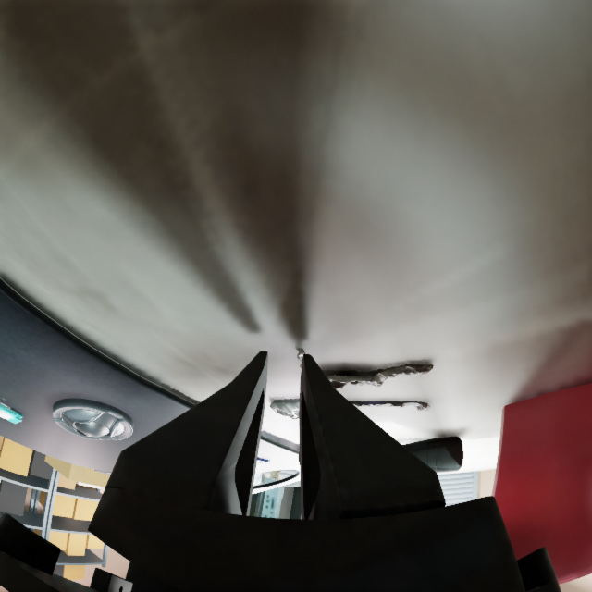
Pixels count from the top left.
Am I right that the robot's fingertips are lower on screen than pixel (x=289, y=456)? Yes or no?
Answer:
no
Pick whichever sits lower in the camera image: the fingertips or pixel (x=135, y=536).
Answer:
pixel (x=135, y=536)
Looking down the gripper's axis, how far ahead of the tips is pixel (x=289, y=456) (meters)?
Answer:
about 0.163 m
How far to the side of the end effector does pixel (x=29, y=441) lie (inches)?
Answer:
13.4 in to the left
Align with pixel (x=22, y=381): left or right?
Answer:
left
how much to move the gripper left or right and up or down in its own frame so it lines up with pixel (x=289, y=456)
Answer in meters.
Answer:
0.007 m to the left and 0.347 m down
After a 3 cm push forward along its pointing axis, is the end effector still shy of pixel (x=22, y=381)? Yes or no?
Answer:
no
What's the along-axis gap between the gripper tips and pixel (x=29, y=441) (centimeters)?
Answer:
about 2.2 cm
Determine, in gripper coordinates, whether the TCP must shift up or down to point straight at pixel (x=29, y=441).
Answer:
down
